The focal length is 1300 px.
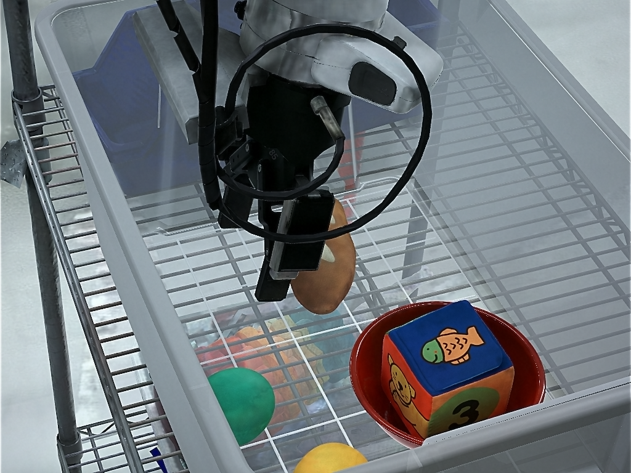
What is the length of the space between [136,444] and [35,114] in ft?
1.508

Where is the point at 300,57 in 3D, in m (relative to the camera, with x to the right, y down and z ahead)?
(-0.009, -0.110, 0.802)

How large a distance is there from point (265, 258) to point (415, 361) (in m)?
0.194

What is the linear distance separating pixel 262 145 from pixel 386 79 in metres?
0.125

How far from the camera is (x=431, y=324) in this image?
1.044 metres

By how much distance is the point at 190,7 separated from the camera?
0.852 metres

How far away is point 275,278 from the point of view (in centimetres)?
88.1

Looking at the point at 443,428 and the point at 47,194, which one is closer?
the point at 443,428

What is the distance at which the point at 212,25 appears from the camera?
682 mm

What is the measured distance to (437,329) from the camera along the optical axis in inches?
40.98

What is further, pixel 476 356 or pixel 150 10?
pixel 476 356

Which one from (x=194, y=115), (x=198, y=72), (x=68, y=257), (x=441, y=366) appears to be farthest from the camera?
(x=68, y=257)

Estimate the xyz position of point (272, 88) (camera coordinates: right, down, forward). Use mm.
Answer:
(-28, -94, 827)

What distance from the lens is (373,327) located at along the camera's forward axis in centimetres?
109.1

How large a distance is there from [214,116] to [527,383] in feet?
1.513

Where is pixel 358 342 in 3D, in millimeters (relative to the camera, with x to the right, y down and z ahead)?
(36, 88, 1077)

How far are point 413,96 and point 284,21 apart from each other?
0.091 metres

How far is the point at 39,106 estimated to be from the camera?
54.78 inches

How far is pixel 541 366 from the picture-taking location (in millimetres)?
1067

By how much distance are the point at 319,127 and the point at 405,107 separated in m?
0.069

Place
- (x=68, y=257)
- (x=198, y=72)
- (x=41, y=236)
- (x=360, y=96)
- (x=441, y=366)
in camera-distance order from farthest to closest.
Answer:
(x=41, y=236) > (x=68, y=257) > (x=441, y=366) > (x=360, y=96) > (x=198, y=72)

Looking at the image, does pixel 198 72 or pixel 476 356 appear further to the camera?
pixel 476 356

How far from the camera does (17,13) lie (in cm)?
130.9
